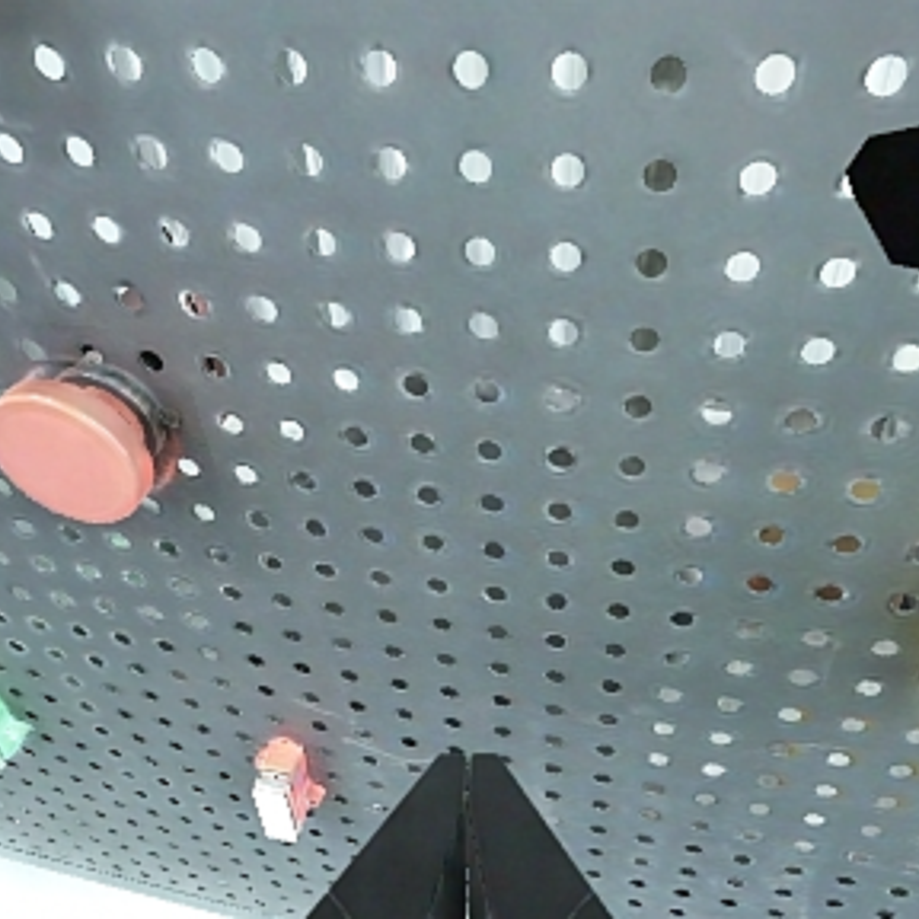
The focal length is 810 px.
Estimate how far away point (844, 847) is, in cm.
25.0
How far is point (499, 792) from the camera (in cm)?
10.0
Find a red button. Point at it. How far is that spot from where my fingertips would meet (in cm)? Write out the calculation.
Where the fingertips would meet: pixel (467, 787), depth ≈ 11.5 cm
Red button: pixel (52, 419), depth ≈ 17.8 cm
Ahead = object depth - fingertip depth = 17.8 - 11.5 = 6.3 cm
Right of the fingertips ≈ -9.2 cm
Down from the fingertips ≈ -5.5 cm
Straight-line distance = sqrt(ahead^2 + right^2 + down^2) = sqrt(6.3^2 + (-9.2)^2 + (-5.5)^2) = 12.4 cm
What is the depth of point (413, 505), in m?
0.200
